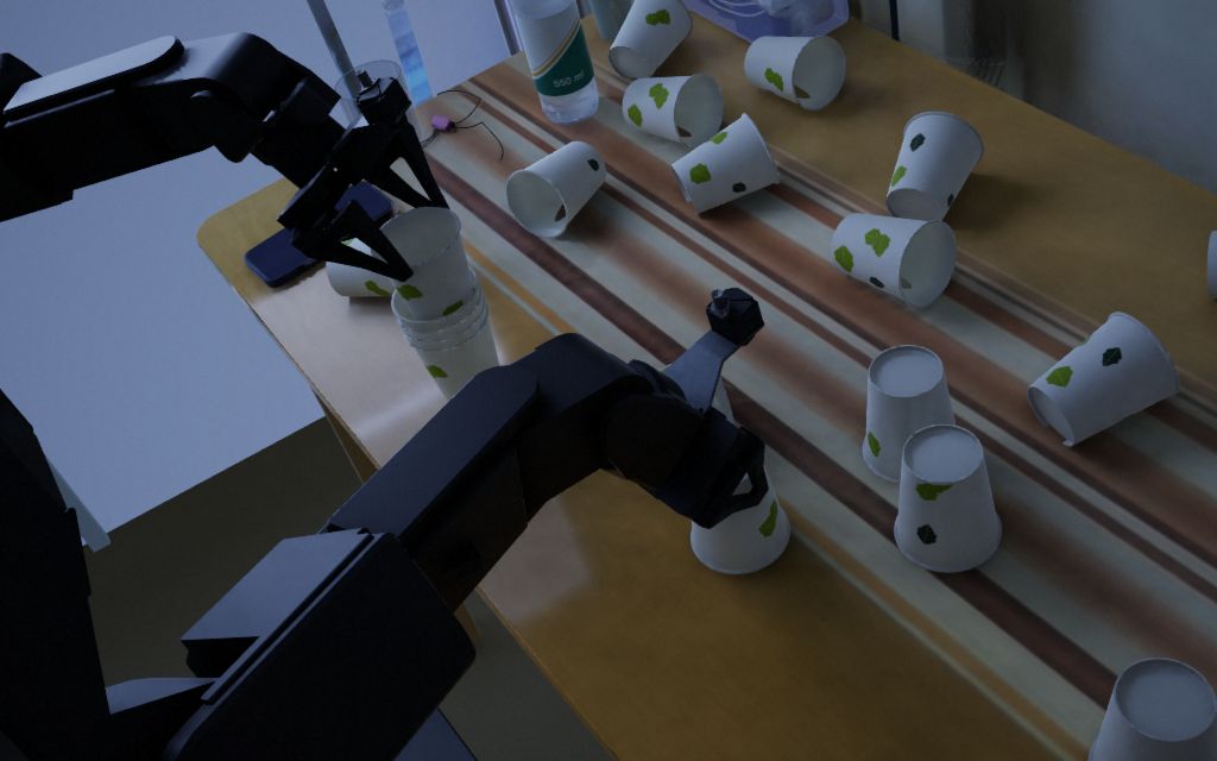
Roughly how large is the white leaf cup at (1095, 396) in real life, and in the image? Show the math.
Actual size ≈ 9.4 cm
Edges: (1057, 430), (1159, 341)
Apparent size = √((1159 − 1057)² + (430 − 341)²) = 135 px
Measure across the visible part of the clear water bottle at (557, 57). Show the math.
Actual size ≈ 6.3 cm
Edges: (529, 65), (588, 50)
Apparent size = √((588 − 529)² + (65 − 50)²) = 61 px
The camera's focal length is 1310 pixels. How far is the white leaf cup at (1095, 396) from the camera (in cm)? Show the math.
Depth = focal length × actual size ÷ apparent size = 1310 × 9.4 ÷ 135 = 91.2 cm
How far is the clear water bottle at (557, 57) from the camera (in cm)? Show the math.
Depth = focal length × actual size ÷ apparent size = 1310 × 6.3 ÷ 61 = 135.3 cm
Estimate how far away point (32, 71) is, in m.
1.037
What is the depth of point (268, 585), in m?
0.622
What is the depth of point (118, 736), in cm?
52.4
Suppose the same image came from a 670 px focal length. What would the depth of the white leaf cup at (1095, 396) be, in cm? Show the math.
Depth = focal length × actual size ÷ apparent size = 670 × 9.4 ÷ 135 = 46.7 cm
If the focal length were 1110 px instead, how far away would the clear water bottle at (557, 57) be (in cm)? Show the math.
Depth = focal length × actual size ÷ apparent size = 1110 × 6.3 ÷ 61 = 114.6 cm
